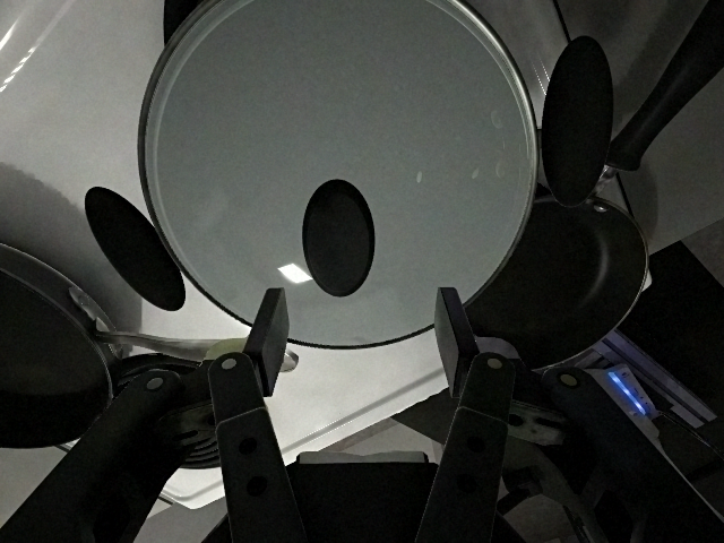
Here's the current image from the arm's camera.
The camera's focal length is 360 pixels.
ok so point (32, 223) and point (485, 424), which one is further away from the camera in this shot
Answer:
point (32, 223)
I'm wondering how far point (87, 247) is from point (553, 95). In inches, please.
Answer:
about 16.6 inches
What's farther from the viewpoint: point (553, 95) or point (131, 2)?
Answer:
point (131, 2)
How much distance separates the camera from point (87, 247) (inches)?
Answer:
about 14.3 inches
